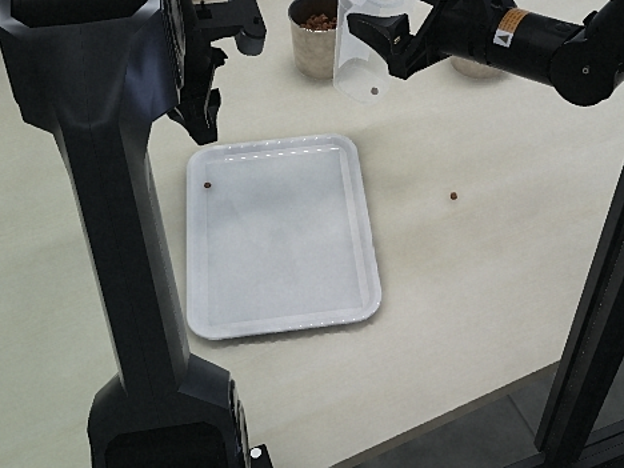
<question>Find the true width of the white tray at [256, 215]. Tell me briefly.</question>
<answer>The white tray at [256, 215] has a width of 19.4 centimeters.</answer>
